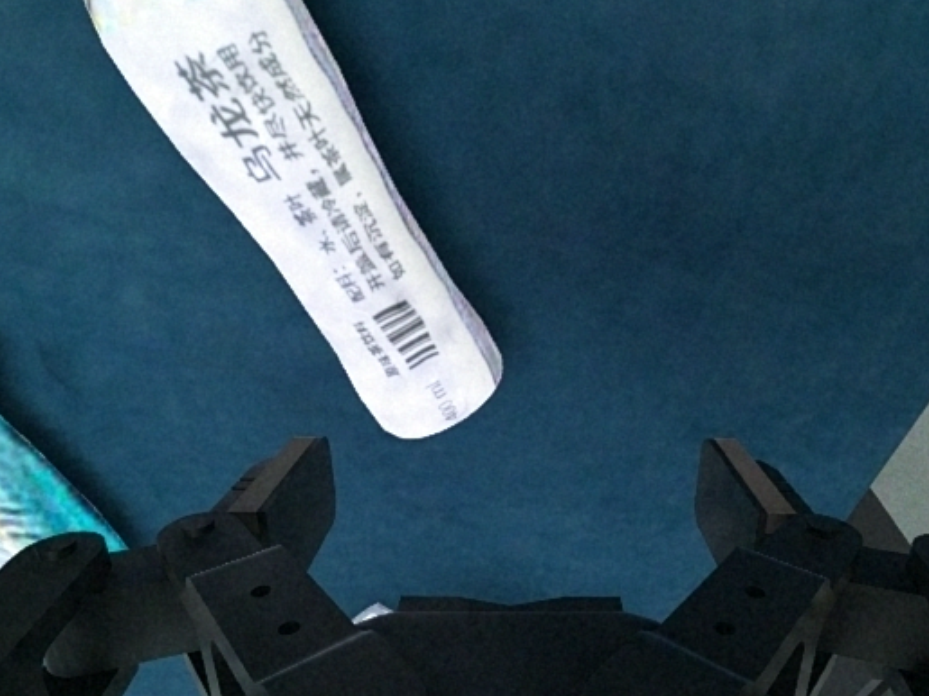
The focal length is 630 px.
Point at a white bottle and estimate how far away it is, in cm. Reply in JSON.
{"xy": [349, 228], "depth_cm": 22.6}
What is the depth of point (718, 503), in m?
0.133
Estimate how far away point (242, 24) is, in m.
0.189
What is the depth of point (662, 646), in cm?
6.7
